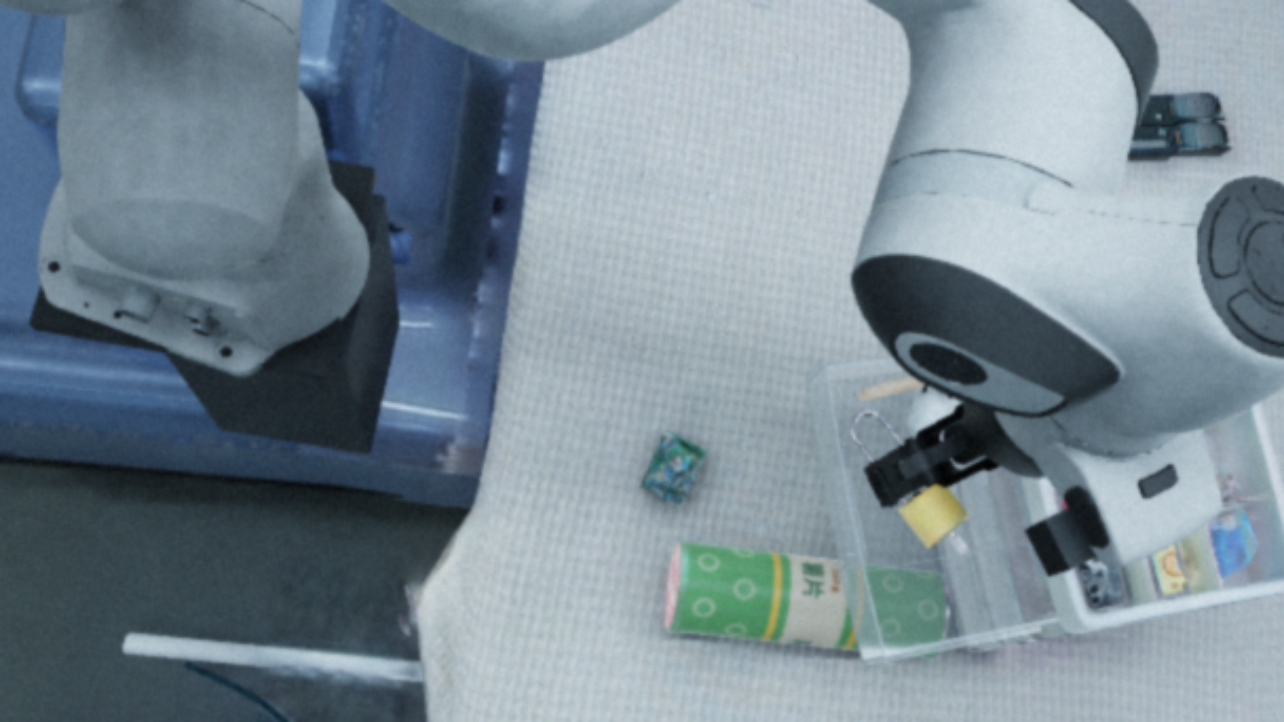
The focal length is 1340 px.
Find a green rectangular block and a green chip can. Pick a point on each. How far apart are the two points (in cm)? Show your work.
Green rectangular block: at (674, 457), depth ≈ 102.7 cm
Green chip can: at (782, 581), depth ≈ 98.1 cm
Gap across the image ≈ 12.1 cm
Depth gap = 102.7 − 98.1 = 4.6 cm
Distance = √(gap across the image² + depth gap²) = √(12.1² + 4.6²) = 12.9 cm
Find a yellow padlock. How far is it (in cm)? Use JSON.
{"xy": [919, 514], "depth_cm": 93.6}
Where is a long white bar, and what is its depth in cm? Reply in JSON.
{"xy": [355, 663], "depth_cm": 161.1}
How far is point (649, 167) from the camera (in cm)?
111.3
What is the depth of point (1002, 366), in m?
0.507
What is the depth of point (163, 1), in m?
0.646
